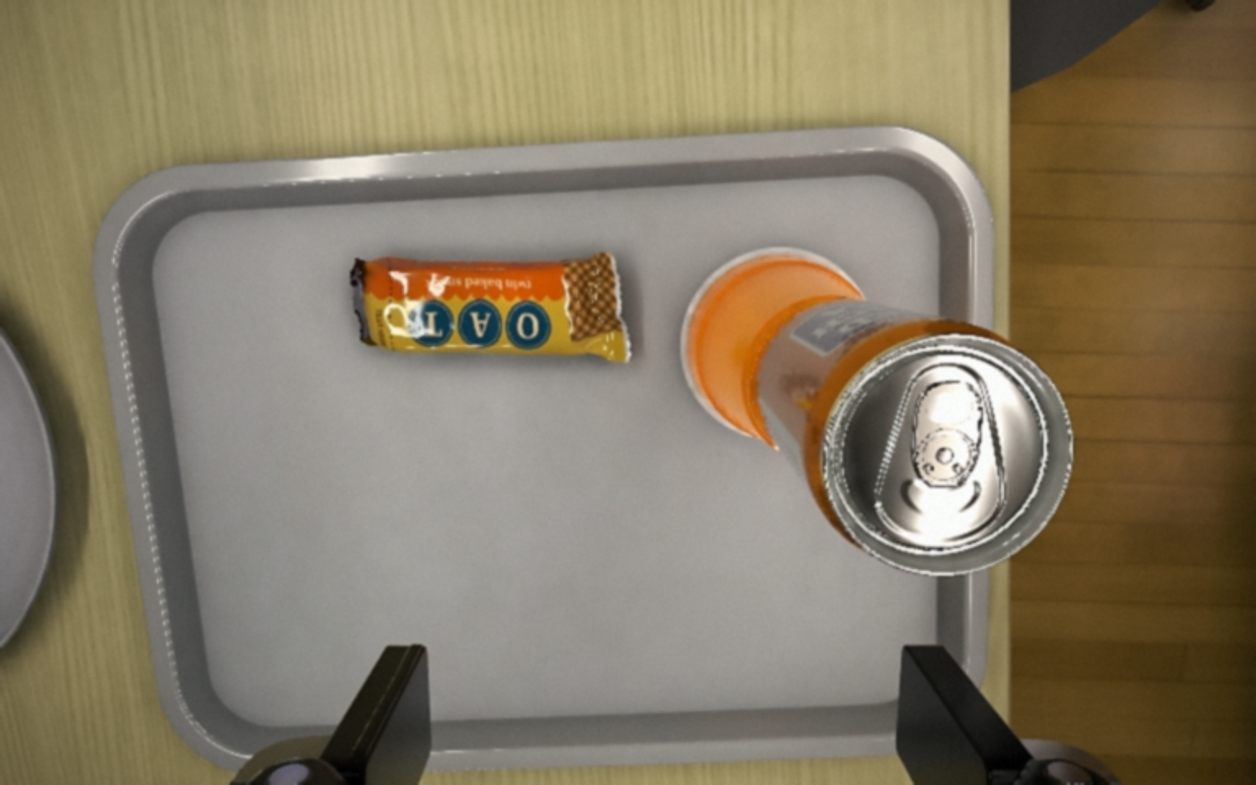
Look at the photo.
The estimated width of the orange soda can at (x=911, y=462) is 5.5 cm.
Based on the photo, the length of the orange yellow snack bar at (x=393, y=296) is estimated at 12.5 cm.
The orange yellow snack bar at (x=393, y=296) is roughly 4.1 cm across.
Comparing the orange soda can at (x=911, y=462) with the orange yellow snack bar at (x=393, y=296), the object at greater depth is the orange yellow snack bar.
